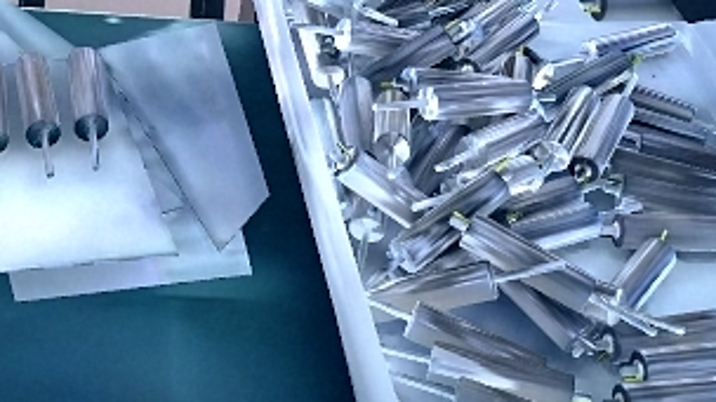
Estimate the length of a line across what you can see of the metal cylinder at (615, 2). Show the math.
Real size ~ 3.5 cm
Edge pixels: (579, 2), (670, 2)
Size in the image = 670 - 579 = 91 px
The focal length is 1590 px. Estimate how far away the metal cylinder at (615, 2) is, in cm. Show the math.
Distance from the camera = focal length * real size / size in the image = 1590 * 3.5 / 91 = 61.2 cm
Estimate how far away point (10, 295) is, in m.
0.600
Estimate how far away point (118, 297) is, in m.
0.605
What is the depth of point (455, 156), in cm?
63.6
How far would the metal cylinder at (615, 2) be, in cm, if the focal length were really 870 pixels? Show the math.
Distance from the camera = focal length * real size / size in the image = 870 * 3.5 / 91 = 33.5 cm
